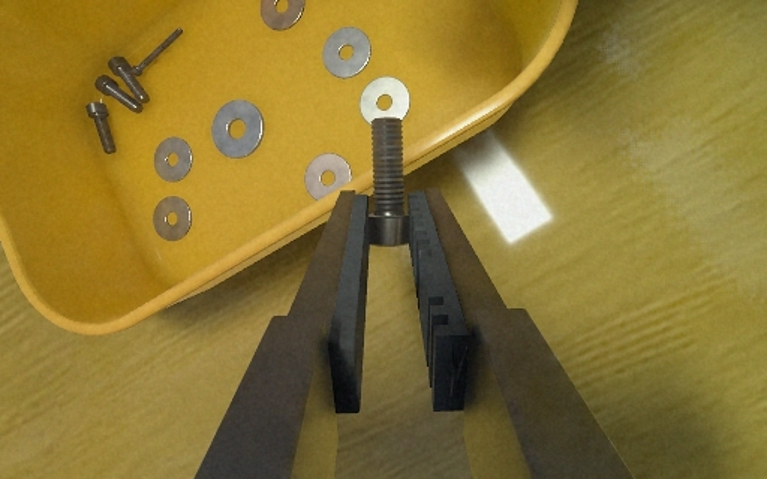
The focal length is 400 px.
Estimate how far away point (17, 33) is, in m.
0.188
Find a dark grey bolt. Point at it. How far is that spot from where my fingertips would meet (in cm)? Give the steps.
Where the fingertips would meet: at (390, 214), depth ≈ 9.7 cm
Dark grey bolt: at (119, 68), depth ≈ 21.7 cm
Ahead = object depth - fingertip depth = 21.7 - 9.7 = 12.0 cm
Right of the fingertips ≈ -14.6 cm
Down from the fingertips ≈ -8.8 cm
Distance = sqrt(ahead^2 + right^2 + down^2) = sqrt(12.0^2 + (-14.6)^2 + (-8.8)^2) = 20.8 cm
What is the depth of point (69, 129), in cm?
21.4
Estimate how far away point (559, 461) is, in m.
0.027
